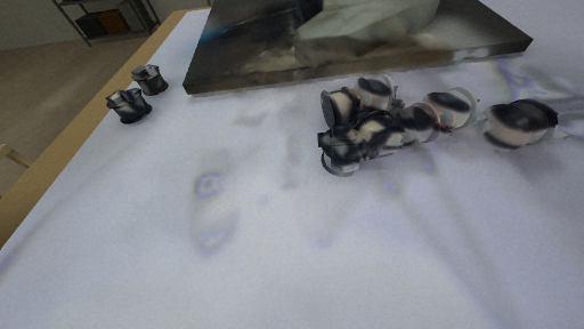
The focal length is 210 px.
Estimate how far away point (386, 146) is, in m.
0.15
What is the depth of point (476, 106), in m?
0.15
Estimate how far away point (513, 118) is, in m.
0.14
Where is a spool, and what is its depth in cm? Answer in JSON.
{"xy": [422, 121], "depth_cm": 15.1}
